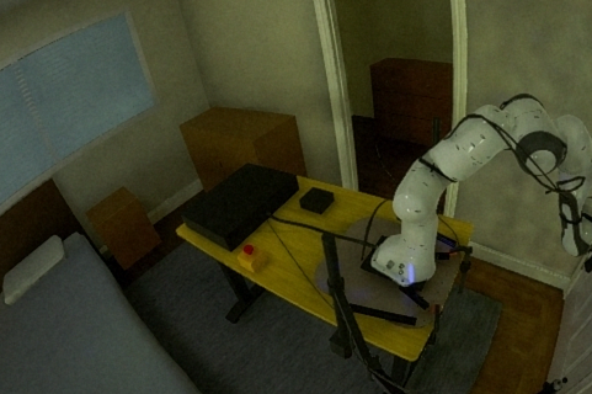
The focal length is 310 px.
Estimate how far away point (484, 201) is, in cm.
164.4
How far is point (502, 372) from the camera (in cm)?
123.4
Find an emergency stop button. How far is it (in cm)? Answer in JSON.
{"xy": [254, 262], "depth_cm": 113.0}
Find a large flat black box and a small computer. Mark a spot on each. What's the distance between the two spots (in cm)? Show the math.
Large flat black box: at (235, 197), depth ≈ 142.7 cm
Small computer: at (325, 200), depth ≈ 134.6 cm
Offset in the image plane ≈ 40.8 cm
Depth offset = 142.7 − 134.6 = 8.1 cm
Total distance = √(offset in the image plane² + depth offset²) = √(40.8² + 8.1²) = 41.6 cm
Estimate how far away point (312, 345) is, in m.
1.665
